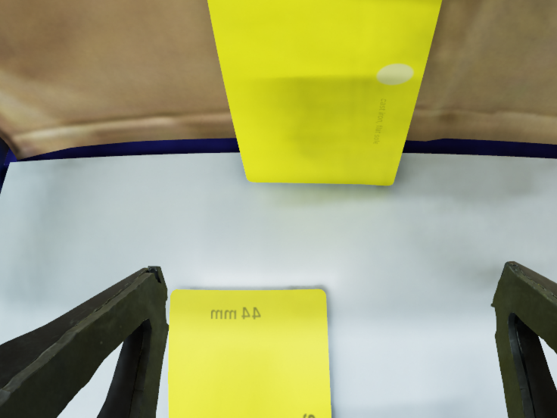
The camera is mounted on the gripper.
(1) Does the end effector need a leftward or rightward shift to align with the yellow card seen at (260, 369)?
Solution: For the yellow card seen at (260, 369), it's left.
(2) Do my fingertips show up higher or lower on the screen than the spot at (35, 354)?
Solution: The fingertips are higher in the photo.
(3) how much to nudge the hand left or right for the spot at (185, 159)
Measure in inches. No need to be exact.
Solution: 3 in left, approximately.
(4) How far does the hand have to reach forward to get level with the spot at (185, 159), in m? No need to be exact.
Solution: I'd say 0.12 m.
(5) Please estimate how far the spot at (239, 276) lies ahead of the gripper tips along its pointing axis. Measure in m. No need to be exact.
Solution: I'd say 0.06 m.
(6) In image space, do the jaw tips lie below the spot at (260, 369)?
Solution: Nope.
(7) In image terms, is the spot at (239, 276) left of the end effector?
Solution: yep
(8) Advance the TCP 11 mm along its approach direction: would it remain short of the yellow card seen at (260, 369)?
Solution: yep
